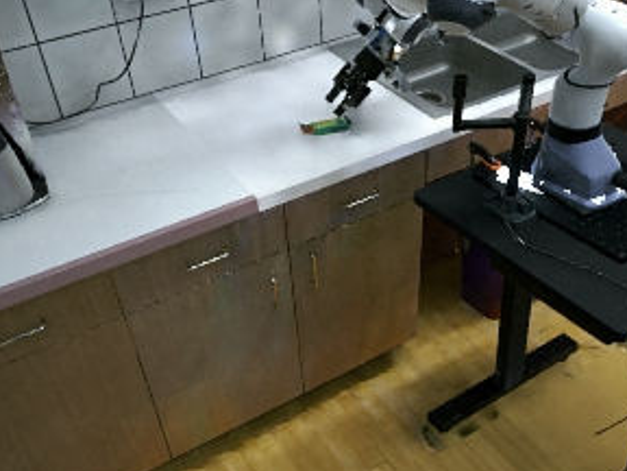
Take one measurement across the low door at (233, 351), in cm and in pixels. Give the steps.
Actual size ≈ 42.6 cm
Edge pixels: (148, 385), (295, 327)
Size in pixels = sqrt((295 - 148)^2 + (385 - 327)^2) = 158 px
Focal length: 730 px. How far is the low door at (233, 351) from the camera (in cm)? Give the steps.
Distance = focal length * actual size / size in pixels = 730 * 42.6 / 158 = 196.8 cm
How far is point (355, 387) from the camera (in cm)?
238.0
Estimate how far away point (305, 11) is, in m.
2.146
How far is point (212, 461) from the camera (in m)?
2.178
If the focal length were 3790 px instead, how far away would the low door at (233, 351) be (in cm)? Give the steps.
Distance = focal length * actual size / size in pixels = 3790 * 42.6 / 158 = 1021.9 cm
